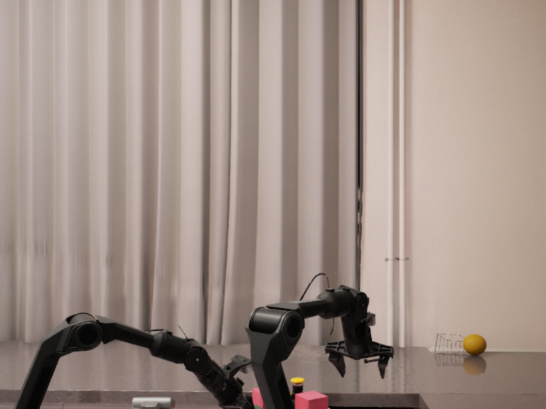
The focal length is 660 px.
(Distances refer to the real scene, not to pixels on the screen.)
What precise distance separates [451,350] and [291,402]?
4.176 feet

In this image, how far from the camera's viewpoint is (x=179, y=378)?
203.9 cm

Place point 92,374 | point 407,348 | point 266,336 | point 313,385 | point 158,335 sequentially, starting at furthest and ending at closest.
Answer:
point 407,348 → point 92,374 → point 313,385 → point 158,335 → point 266,336

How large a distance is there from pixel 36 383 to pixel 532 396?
133.2cm

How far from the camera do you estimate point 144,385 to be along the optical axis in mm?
1967

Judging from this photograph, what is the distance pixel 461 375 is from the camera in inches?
81.61

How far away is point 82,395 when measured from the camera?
1.915 metres

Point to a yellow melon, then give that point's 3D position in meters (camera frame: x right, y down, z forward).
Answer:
(473, 346), at (0.712, 0.502, 2.323)

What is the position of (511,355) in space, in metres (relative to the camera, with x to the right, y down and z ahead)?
(0.856, 0.542, 2.354)

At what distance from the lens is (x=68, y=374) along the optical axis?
2090 millimetres

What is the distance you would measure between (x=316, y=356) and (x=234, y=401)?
88.5 centimetres

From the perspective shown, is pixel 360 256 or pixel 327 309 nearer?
pixel 327 309

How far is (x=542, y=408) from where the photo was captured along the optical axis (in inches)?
68.59

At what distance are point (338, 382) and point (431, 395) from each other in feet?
0.940

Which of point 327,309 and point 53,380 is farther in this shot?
point 53,380

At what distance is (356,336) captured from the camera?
4.827 feet

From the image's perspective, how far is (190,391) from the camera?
1.904 metres

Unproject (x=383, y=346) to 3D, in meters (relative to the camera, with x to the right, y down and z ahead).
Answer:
(0.255, 0.329, 1.515)
